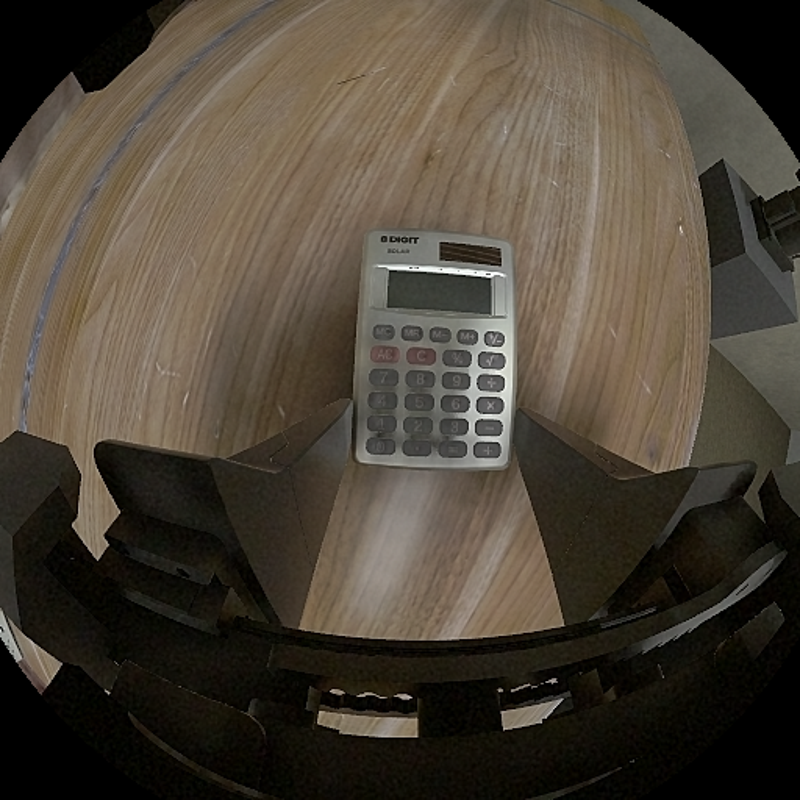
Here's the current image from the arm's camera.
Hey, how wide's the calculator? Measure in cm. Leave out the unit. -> 5.6
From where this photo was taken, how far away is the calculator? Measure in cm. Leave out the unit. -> 10.7
